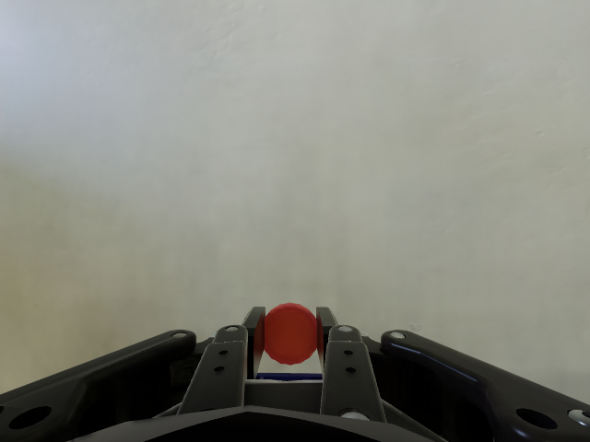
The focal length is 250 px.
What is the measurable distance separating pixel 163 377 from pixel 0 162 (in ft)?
1.54

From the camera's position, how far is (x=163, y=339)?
8.9 centimetres

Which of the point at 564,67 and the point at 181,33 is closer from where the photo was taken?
the point at 564,67

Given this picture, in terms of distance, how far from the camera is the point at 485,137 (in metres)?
0.26

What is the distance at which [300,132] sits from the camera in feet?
0.96

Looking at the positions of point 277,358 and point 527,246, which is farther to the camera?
point 527,246

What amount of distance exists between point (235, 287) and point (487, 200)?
0.29 meters

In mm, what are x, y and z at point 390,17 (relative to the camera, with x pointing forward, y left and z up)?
(280, -105, 224)

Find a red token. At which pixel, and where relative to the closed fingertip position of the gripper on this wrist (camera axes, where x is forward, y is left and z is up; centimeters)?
(280,331), offset (-0.3, 0.5, -0.1)

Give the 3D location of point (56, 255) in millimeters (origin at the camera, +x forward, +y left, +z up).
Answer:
(336, 315, -46)

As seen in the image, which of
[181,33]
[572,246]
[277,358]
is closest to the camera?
[277,358]

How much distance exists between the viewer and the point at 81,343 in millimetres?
327

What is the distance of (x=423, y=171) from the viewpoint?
27.1 centimetres

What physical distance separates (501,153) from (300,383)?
30.7 centimetres

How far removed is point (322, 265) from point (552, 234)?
230mm

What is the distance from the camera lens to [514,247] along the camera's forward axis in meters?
0.26

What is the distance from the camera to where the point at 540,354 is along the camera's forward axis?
25.1 centimetres

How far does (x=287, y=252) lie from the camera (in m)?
0.29
